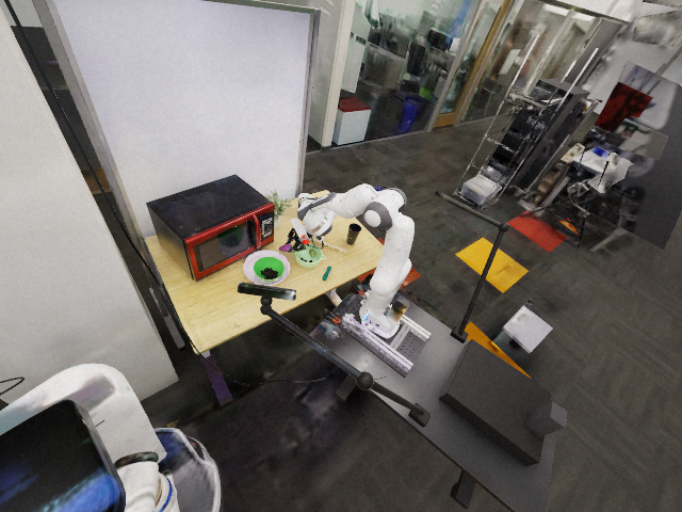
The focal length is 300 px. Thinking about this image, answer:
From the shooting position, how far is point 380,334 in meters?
1.503

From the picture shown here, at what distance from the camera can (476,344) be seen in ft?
5.064

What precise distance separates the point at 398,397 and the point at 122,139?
153.1cm

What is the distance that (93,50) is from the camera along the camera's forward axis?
105.8 cm

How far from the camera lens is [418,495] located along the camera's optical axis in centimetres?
176.0

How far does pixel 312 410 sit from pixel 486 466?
1.075m

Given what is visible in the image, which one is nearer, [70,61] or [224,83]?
[70,61]

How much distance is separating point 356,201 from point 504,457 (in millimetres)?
1259

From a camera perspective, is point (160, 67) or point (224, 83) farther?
point (224, 83)

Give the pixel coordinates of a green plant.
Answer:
(277, 220)

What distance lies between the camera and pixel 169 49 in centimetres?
119.2

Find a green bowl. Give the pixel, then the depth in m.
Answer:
(276,266), 1.613 m

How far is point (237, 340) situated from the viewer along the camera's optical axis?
2.167 m

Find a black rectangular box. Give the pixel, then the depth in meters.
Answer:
[471, 380], 1.398 meters

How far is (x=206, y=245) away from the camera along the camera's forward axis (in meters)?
1.357

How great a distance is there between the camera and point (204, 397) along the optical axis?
6.170 ft

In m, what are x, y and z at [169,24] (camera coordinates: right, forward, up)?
(-0.656, 1.144, 0.889)

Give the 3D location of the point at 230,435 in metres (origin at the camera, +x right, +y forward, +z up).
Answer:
(-0.655, 1.773, -1.067)

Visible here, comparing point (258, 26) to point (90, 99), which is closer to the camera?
point (90, 99)

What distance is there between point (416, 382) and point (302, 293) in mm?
709
